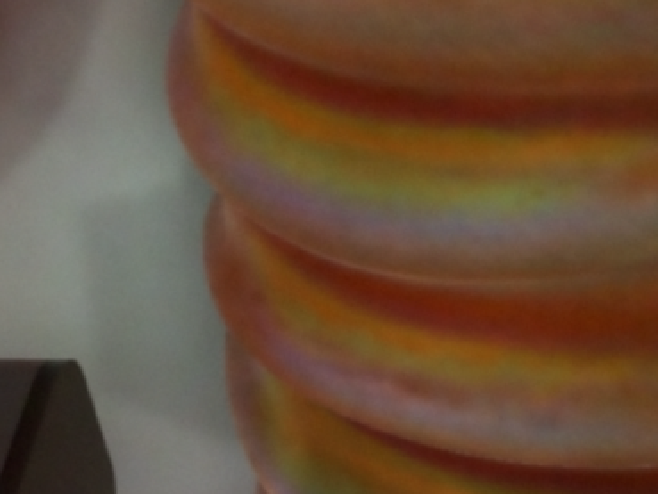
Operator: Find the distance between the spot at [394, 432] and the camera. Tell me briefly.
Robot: I'd say 8.7 cm.
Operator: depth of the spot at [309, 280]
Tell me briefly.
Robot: Close to 8.7 cm.
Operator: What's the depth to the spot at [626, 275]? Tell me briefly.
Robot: 7.5 cm.
